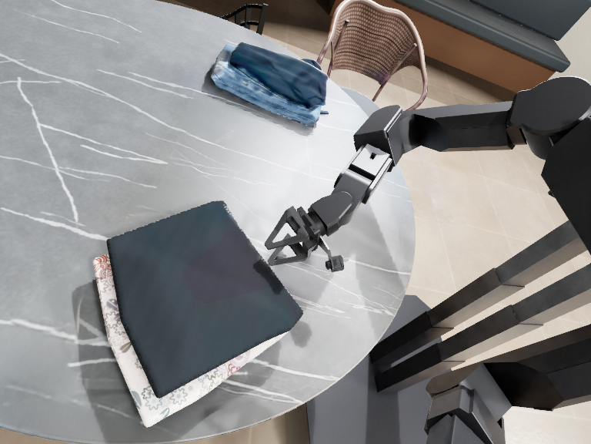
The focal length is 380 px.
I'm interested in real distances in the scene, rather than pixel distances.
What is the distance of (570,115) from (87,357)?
0.89m

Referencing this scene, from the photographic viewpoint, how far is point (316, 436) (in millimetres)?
1141

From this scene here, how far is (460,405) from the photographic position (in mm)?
592

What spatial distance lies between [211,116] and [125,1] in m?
0.53

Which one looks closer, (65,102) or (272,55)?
(65,102)

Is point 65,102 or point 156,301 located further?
point 65,102

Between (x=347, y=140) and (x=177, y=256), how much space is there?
700 millimetres

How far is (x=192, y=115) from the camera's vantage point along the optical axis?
99.6 cm

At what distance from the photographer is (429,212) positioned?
2.35 m

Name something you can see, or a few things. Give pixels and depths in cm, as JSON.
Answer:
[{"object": "chair", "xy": [397, 45], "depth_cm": 190.9}, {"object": "blue folded jeans", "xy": [238, 87], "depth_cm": 106.8}]

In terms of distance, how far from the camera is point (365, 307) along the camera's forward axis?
2.729 feet

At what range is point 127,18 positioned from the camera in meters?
1.14

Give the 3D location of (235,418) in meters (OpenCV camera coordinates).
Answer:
(-0.097, 0.318, 0.619)

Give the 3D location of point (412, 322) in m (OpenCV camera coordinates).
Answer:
(0.355, 0.306, 1.163)

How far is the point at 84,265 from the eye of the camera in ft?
2.22

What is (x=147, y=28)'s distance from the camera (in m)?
1.15

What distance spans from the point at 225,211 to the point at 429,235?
173.4cm

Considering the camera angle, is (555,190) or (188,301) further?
(555,190)
